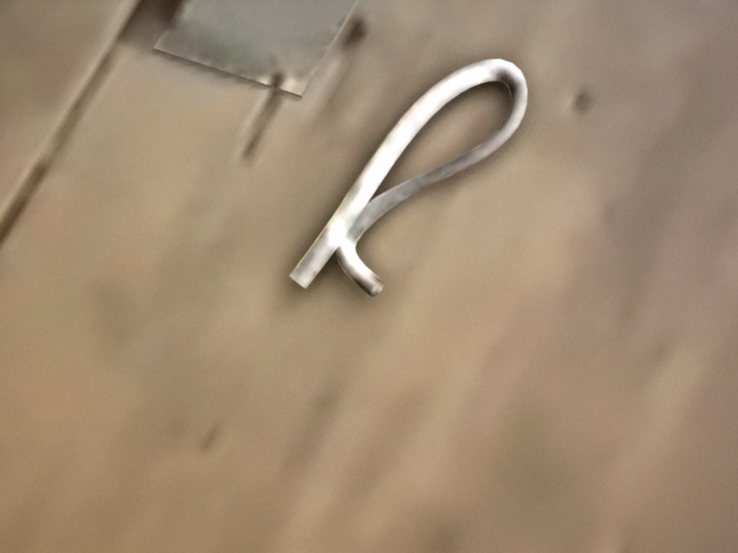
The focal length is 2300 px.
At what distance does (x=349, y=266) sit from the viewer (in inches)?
17.95

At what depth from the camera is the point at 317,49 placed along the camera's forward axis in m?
0.48

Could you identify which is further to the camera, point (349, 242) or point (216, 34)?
point (216, 34)

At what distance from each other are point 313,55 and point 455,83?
0.03 m

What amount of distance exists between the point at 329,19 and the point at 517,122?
0.162ft

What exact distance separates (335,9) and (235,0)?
0.074 feet

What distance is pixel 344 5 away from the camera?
485mm

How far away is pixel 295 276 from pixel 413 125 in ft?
0.13

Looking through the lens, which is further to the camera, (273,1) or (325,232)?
(273,1)

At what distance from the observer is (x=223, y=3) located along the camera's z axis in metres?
0.49

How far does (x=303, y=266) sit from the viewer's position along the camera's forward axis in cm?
45.8

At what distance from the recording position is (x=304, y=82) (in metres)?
0.48

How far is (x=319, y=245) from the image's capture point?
1.501 feet

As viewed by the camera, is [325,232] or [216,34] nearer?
[325,232]

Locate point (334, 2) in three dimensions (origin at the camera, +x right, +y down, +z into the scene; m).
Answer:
(-0.007, -0.058, 0.486)

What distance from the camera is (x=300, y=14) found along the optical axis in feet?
1.59

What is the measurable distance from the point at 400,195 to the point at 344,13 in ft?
0.15

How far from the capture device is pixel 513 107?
18.28 inches

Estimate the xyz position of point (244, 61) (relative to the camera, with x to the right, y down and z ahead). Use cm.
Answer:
(-2.6, -4.5, 48.5)

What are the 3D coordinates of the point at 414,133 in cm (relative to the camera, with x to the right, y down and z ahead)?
(0.9, -2.9, 46.7)
